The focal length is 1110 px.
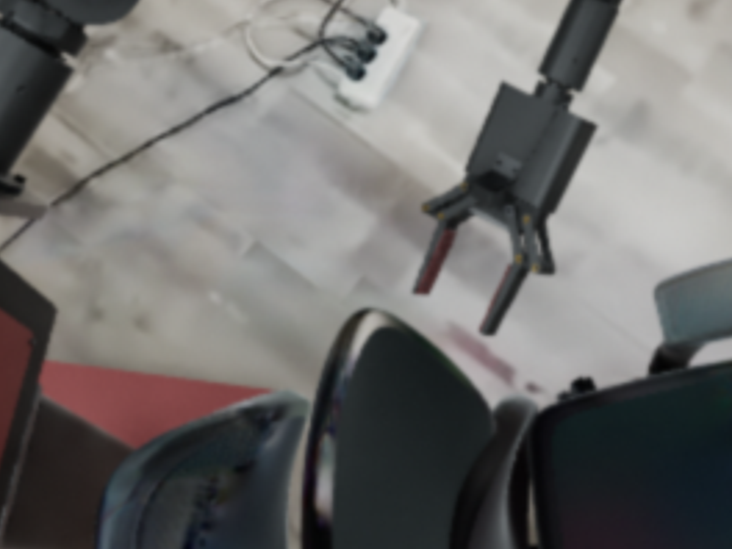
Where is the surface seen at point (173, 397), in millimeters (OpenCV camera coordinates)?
(-317, 203, 1917)

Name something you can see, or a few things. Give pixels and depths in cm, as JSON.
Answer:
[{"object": "white power strip", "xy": [359, 79], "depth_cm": 205.9}]

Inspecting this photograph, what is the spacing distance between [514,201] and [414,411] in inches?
9.36

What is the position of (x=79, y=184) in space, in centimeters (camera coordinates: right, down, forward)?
(-51.6, -16.7, 206.9)

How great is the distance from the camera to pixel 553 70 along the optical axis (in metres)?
0.995

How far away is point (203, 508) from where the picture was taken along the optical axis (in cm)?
80.3

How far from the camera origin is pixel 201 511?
0.802 m

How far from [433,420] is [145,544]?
1.370ft

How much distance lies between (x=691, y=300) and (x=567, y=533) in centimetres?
34.2

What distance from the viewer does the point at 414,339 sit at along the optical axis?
1074 millimetres

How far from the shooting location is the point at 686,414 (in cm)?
141.0

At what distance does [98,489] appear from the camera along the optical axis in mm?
1401

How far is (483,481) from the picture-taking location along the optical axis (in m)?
1.215

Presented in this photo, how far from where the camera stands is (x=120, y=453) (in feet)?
4.823

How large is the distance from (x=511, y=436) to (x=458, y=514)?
0.398ft
